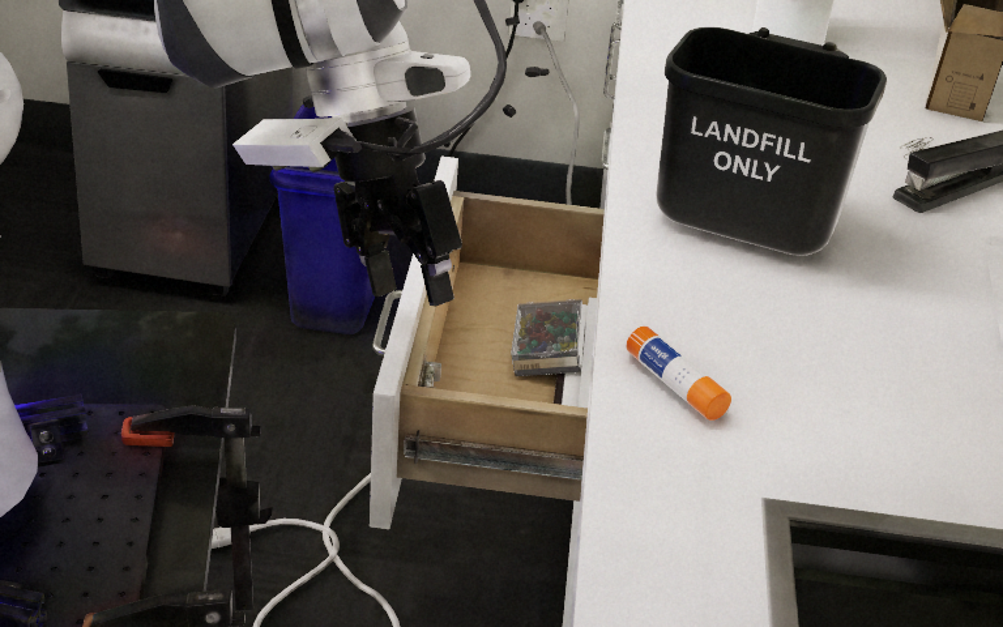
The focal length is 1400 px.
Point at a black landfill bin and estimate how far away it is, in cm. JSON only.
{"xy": [754, 101], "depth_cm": 123.6}
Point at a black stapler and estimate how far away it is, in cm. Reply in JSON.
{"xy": [930, 174], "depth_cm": 140.0}
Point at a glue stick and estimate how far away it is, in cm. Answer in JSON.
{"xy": [671, 374], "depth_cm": 112.9}
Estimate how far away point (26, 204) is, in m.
2.92
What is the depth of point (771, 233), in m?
1.31
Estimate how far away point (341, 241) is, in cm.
246.2
